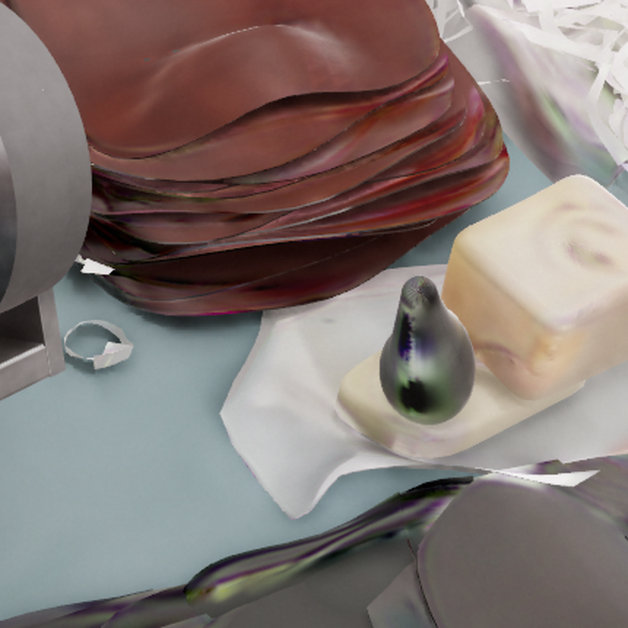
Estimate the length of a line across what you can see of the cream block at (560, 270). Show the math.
Real size ≈ 12.5 cm
Endpoints: (525, 200), (609, 367)
Size in pixels = sqrt((609 - 525)^2 + (367 - 200)^2) = 187 px
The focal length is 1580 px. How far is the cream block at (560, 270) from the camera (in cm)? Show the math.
Depth = focal length * real size / size in pixels = 1580 * 12.5 / 187 = 105.6 cm
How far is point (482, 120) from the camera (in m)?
1.167
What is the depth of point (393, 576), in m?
0.947
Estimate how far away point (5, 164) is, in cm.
40.3
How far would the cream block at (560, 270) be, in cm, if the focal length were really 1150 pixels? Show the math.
Depth = focal length * real size / size in pixels = 1150 * 12.5 / 187 = 76.9 cm
